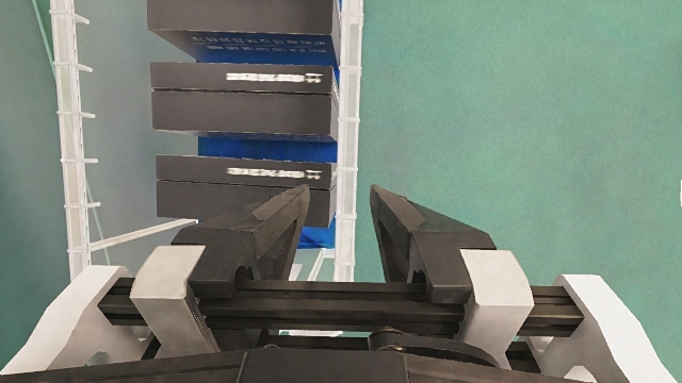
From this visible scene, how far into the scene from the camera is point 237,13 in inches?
8.64

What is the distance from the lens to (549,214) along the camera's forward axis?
338 mm

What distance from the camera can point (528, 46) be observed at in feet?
1.043

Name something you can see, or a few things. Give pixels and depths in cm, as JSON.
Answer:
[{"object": "black box", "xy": [292, 125], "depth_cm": 22.6}]

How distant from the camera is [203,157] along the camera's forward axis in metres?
0.233

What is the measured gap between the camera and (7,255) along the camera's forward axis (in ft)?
0.983

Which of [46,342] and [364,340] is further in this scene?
[364,340]

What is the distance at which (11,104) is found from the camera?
31.4 centimetres

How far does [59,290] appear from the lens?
0.329 metres

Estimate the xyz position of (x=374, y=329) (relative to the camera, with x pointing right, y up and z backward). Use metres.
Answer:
(0.009, -0.039, -0.082)

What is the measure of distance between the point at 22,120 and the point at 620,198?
67.0cm

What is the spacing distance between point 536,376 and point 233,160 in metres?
0.223

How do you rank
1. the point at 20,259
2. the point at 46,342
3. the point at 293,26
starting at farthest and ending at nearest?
the point at 20,259 → the point at 293,26 → the point at 46,342

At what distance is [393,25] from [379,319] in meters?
0.328

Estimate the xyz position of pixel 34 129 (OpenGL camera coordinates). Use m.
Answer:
(-0.340, 0.069, -0.325)

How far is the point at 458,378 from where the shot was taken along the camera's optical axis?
53 mm

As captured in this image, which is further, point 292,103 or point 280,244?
point 292,103

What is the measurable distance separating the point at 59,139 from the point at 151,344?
0.366 meters
